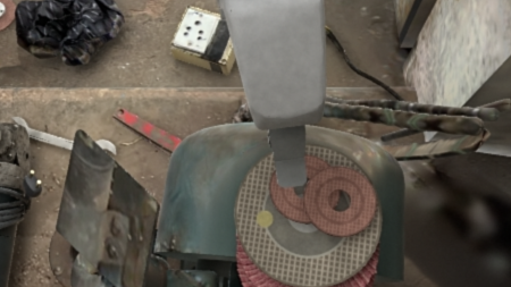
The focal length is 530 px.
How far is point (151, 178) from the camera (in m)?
0.683
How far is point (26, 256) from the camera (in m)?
0.677
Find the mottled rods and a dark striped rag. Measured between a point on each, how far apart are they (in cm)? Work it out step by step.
Mottled rods: at (425, 121), depth ≈ 41.4 cm
Dark striped rag: at (94, 16), depth ≈ 76.7 cm
Gap in the image plane ≈ 36.6 cm
Depth gap = 76.7 − 41.4 = 35.3 cm
Straight-line distance = √(gap in the image plane² + depth gap²) = √(36.6² + 35.3²) = 50.8 cm
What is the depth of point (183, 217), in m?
0.454
